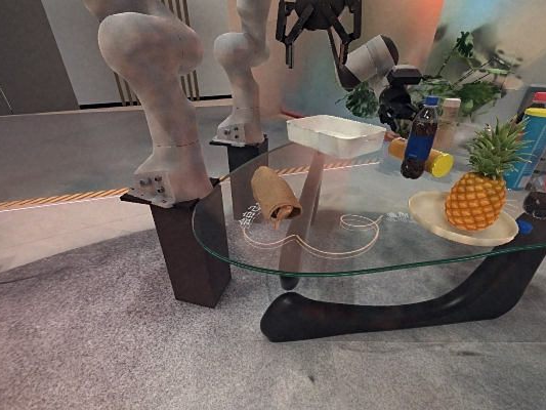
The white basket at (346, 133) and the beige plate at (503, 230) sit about 0.726 m from each other.
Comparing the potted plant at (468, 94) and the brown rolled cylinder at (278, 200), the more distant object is the potted plant.
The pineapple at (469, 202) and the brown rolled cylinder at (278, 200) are 0.370 m apart.
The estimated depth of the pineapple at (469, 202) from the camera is 0.501 m.
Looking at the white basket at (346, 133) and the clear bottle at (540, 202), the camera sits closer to the clear bottle.
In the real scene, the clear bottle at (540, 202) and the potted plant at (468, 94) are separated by 1.324 m, point to point.
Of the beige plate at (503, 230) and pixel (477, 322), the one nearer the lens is the beige plate at (503, 230).
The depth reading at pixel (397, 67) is 0.761 m.
